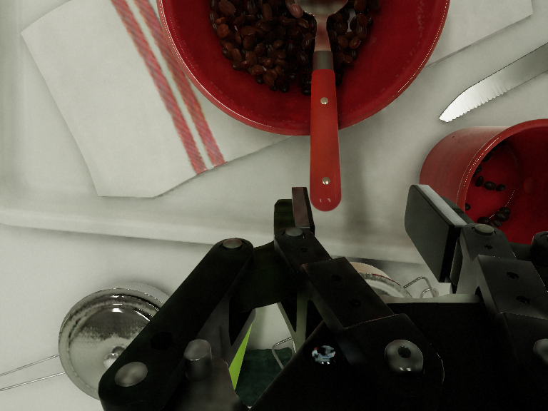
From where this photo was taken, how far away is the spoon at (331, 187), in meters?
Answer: Approximately 0.213 metres
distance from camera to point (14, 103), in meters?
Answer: Approximately 0.285 metres
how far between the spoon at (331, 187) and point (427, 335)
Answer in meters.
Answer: Approximately 0.135 metres
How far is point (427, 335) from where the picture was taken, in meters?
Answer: Approximately 0.084 metres
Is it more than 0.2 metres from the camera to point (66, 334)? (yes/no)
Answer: Yes
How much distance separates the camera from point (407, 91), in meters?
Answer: Approximately 0.289 metres
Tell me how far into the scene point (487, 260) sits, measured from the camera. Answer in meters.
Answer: Approximately 0.098 metres
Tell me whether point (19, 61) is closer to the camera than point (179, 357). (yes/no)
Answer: No
